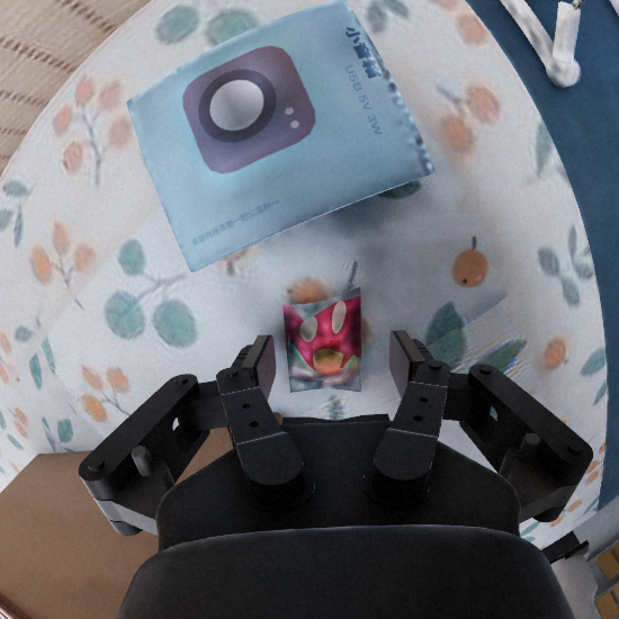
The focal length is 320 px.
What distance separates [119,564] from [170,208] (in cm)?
16.3

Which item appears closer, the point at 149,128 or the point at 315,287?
the point at 149,128

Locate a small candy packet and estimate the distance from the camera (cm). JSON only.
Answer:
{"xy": [319, 348], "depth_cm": 17.0}

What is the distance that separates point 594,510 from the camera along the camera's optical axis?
24.4 centimetres

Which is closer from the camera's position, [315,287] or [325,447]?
[325,447]

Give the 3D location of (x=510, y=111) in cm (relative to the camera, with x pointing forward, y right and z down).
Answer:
(13.3, 11.6, -11.5)

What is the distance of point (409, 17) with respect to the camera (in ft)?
0.393

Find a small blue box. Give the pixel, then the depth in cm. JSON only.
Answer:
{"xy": [260, 167], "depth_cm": 9.1}

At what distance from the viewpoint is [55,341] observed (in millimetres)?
195

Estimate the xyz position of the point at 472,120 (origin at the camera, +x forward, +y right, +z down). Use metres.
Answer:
(0.138, 0.089, -0.105)

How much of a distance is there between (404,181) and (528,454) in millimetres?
87

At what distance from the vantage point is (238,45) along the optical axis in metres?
0.077

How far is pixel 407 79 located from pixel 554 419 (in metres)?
0.170

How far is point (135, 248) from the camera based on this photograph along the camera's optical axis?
0.558 feet

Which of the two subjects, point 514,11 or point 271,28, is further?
point 514,11

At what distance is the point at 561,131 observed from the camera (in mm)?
132

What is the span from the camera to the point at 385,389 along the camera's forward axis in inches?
7.47

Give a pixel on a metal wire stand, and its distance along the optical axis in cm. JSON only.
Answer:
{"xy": [567, 74], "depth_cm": 10.4}

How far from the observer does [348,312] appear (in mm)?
169

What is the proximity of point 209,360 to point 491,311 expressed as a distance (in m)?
0.176
